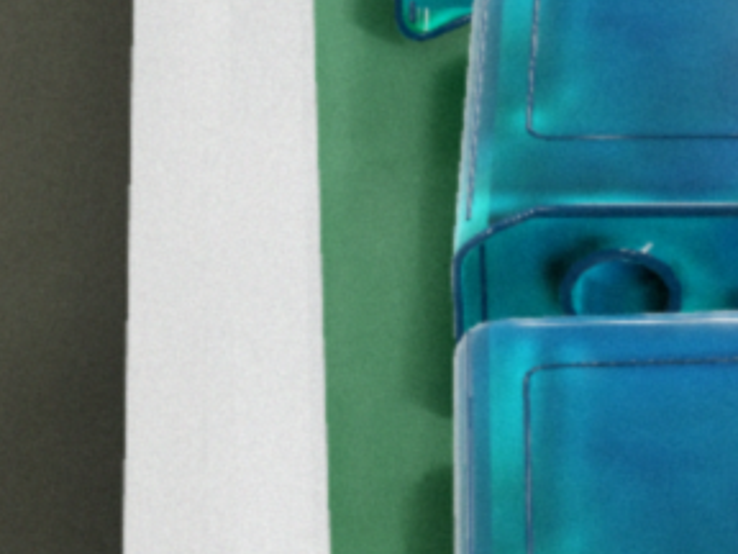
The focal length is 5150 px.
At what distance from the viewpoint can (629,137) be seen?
1.047 m

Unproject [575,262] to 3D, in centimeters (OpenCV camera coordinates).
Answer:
(4.2, -0.3, 104.1)

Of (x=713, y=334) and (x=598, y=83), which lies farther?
(x=598, y=83)

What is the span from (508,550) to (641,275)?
0.414 ft

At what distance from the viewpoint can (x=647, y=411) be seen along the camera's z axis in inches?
38.46

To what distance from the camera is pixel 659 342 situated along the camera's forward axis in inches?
39.11

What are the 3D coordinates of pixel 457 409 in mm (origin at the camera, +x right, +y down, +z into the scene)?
(17, 25, 987)

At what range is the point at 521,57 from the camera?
1072 millimetres

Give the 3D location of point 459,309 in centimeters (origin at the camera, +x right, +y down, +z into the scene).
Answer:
(1.8, 0.6, 103.4)

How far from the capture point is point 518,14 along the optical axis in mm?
1084

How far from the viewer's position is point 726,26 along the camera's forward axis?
1.077 m

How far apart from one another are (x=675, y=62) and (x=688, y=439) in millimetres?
123

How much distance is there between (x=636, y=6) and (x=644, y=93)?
32mm

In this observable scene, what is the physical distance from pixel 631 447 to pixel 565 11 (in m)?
0.145

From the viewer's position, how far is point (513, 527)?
95.2 cm

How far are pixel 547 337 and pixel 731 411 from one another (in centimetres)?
4.2

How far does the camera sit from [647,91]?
1060mm

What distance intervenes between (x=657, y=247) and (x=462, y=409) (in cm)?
7.5

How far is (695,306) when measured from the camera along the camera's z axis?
104.9 centimetres
